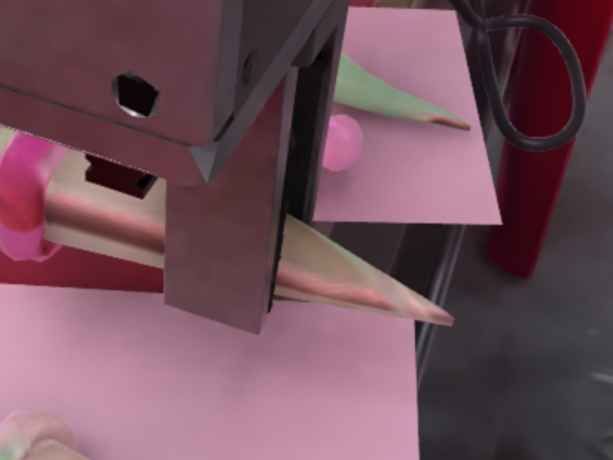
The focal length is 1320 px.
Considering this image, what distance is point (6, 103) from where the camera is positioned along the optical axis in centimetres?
14.2

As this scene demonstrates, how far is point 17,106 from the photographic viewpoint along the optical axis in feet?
0.464

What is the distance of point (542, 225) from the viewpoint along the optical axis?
133.9 cm

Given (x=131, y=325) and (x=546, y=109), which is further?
(x=546, y=109)

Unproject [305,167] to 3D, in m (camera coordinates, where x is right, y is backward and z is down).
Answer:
(0.000, -0.255, -0.012)

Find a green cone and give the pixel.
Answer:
[363, 87]

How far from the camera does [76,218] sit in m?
0.256

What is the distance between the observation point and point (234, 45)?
5.19 inches

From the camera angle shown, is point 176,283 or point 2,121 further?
point 176,283

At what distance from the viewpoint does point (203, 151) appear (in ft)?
0.451

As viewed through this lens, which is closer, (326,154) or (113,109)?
(113,109)

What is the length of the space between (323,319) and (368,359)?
0.016m

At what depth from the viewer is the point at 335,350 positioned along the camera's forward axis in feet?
1.025

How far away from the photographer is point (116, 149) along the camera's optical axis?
0.461 feet

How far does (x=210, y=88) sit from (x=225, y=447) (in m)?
0.171

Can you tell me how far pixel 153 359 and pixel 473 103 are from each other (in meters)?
0.136

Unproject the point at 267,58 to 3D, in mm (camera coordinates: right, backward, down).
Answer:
(-4, -146, -19)

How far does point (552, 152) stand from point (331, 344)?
100.4 cm
